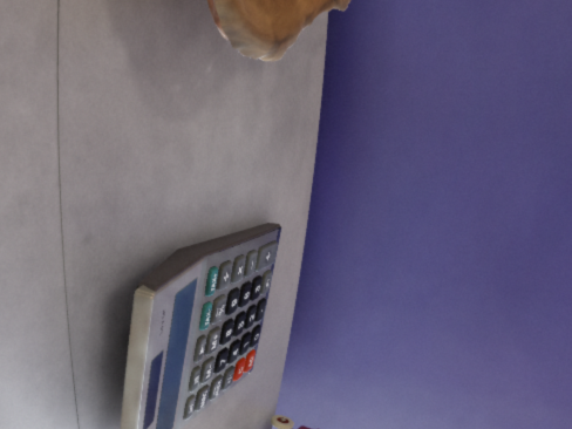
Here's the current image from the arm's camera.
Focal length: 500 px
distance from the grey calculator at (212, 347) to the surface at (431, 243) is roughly 19.9 centimetres
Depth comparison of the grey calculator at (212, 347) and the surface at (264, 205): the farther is the surface at (264, 205).
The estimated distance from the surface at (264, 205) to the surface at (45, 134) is 16.8 centimetres.
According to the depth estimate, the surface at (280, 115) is 28.8 centimetres from the camera.
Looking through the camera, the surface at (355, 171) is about 38.3 centimetres away.
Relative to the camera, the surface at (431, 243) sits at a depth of 37.2 centimetres.
